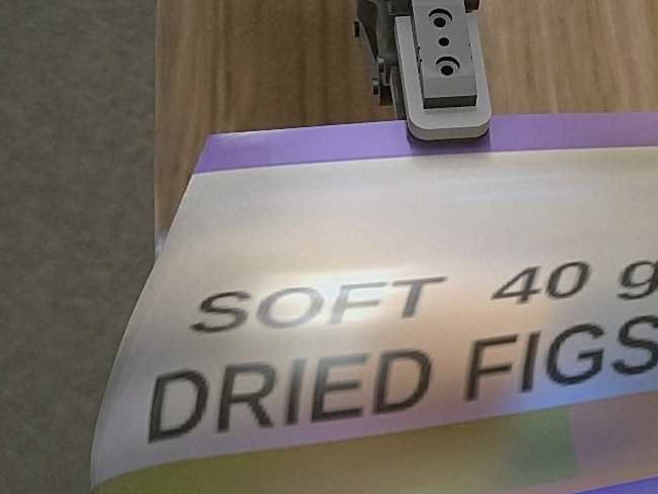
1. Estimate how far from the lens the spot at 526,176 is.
67.6 centimetres.
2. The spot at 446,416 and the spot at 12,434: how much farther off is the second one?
132.2 centimetres.
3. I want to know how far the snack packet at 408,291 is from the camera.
62.4 centimetres.
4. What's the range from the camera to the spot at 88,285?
203.5 centimetres.
